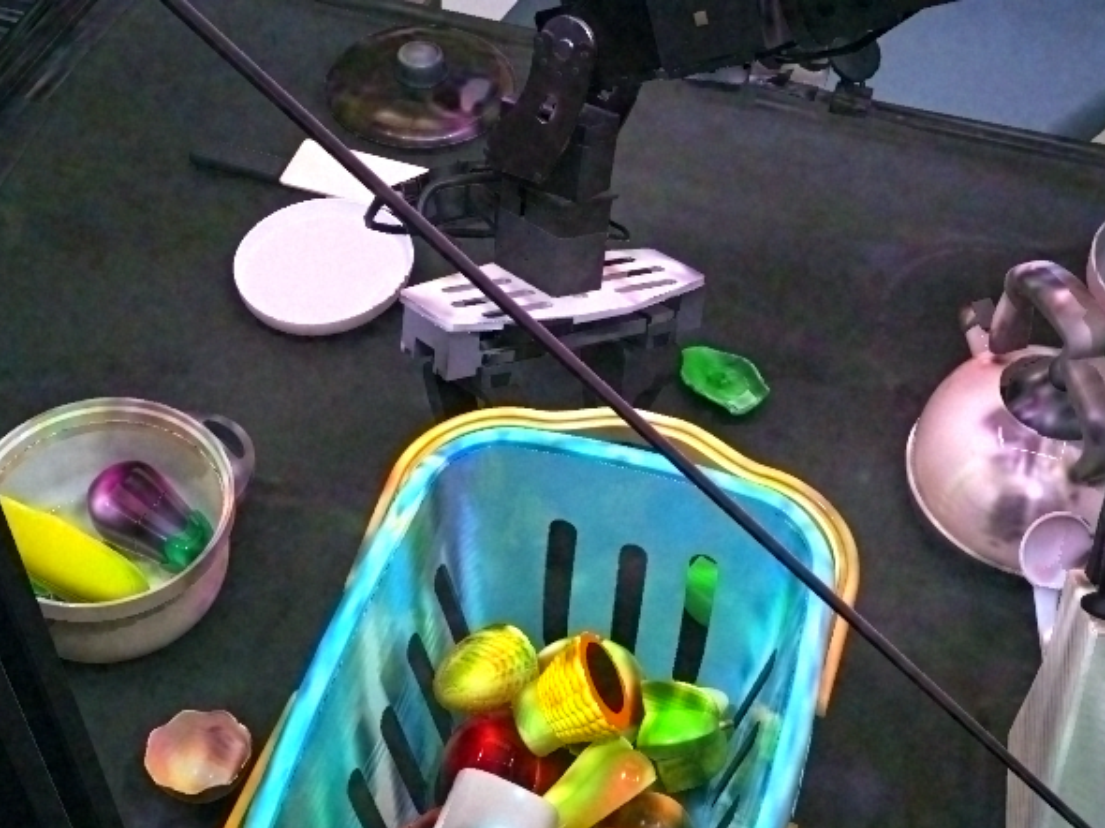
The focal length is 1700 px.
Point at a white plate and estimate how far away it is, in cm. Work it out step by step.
Location: (362, 268)
Edges: (234, 266), (412, 266)
Apparent span = 412 - 234 = 178 px
Actual span ≈ 9.6 cm
Distance = focal length · actual span / apparent span = 1700 · 9.6 / 178 = 91.7 cm
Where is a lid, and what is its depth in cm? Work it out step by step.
Location: (457, 105)
Edges: (324, 88), (518, 88)
Apparent span = 518 - 324 = 194 px
Actual span ≈ 11.9 cm
Distance = focal length · actual span / apparent span = 1700 · 11.9 / 194 = 104.3 cm
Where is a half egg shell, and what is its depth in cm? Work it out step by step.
Location: (191, 770)
Edges: (163, 789), (234, 717)
Apparent span = √((234 - 163)² + (789 - 717)²) = 101 px
Actual span ≈ 4.4 cm
Distance = focal length · actual span / apparent span = 1700 · 4.4 / 101 = 74.1 cm
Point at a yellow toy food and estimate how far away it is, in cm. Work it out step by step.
Location: (469, 667)
Edges: (449, 709), (524, 635)
Apparent span = √((524 - 449)² + (709 - 635)²) = 105 px
Actual span ≈ 4.6 cm
Distance = focal length · actual span / apparent span = 1700 · 4.6 / 105 = 74.5 cm
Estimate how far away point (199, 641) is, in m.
0.784
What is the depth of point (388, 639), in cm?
66.7
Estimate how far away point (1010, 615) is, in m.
0.814
